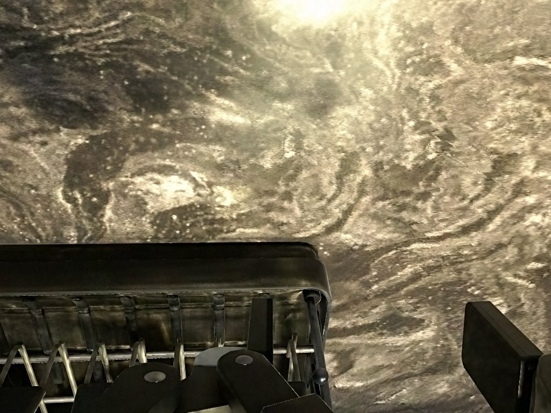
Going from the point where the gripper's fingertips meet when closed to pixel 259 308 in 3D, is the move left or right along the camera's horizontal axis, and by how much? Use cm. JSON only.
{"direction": "left", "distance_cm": 3.3}

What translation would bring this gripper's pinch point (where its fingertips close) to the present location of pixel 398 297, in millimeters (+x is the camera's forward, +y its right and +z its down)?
(234, 67, 34)

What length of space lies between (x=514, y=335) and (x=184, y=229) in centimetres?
24.4

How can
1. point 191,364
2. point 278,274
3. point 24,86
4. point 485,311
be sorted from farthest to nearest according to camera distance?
1. point 191,364
2. point 278,274
3. point 24,86
4. point 485,311

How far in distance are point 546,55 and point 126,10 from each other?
0.757 feet

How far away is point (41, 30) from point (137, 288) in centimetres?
15.1

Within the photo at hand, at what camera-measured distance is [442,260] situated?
38.0 cm

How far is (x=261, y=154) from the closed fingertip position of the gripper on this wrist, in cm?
16.9

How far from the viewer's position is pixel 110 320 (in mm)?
366

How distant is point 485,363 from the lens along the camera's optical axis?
0.144 meters

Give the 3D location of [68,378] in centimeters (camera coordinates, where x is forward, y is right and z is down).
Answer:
(39.9, -15.9, 13.3)

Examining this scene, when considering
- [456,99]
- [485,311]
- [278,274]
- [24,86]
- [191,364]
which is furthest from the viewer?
[191,364]

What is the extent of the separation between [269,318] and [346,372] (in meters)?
0.334

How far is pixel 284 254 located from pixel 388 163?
91 millimetres

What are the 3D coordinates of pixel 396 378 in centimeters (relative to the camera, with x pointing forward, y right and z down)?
(46.1, 10.7, 15.3)

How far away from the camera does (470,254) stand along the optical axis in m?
0.379

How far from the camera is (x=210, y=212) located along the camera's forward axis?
0.338 meters

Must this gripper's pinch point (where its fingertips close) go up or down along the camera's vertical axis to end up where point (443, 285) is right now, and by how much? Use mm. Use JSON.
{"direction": "down", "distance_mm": 23}

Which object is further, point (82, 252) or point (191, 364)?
point (191, 364)

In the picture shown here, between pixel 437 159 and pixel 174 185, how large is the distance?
0.547 ft

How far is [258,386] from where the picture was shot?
0.105m

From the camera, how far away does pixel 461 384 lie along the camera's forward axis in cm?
47.4

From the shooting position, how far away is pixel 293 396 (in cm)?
10.2

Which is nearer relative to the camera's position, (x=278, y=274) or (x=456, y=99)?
(x=456, y=99)

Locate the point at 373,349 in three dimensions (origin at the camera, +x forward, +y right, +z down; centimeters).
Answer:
(43.4, 8.2, 11.9)

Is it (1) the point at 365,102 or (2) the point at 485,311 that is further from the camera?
(1) the point at 365,102

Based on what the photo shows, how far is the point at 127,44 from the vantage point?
27.1cm
